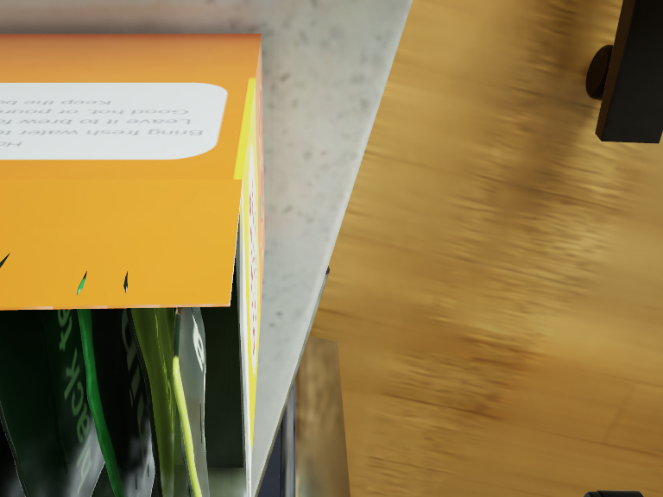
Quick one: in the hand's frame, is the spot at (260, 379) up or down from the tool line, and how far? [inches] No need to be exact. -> The up/down move of the end effector in its own frame that lines it up with the spot at (260, 379) is 4 in down.
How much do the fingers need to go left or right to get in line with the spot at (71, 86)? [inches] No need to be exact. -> Roughly 2 in to the left for the spot at (71, 86).
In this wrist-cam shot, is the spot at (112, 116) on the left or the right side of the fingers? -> The answer is left.
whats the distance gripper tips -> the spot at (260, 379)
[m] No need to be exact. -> Distance is 0.18 m.
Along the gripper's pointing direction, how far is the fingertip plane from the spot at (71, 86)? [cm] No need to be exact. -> That'd be 10 cm.
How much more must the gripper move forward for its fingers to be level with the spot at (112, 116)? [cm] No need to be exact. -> It's 8 cm.
